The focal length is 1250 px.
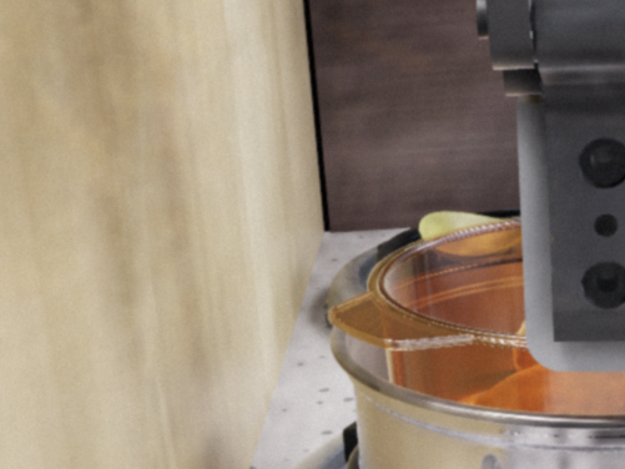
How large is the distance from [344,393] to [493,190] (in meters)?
0.188

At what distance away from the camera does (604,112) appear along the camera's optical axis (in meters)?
0.151

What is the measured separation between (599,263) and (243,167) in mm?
170

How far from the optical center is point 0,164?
0.145 metres

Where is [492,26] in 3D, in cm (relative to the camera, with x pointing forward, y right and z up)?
(13.3, 1.9, 2.2)

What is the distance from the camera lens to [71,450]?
163mm

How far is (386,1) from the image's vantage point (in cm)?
48.9

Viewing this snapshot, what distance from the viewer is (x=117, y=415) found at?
0.186 metres

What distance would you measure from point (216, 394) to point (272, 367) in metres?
0.083

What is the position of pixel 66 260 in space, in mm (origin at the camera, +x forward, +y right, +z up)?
(167, -32, -3)

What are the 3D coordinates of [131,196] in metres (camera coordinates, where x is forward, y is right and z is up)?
(0.203, -0.029, 0.006)

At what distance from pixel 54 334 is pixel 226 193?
134 mm

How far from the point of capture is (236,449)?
0.281 meters

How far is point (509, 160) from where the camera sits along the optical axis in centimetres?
50.0

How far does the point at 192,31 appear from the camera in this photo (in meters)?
0.264

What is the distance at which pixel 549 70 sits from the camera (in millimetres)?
138
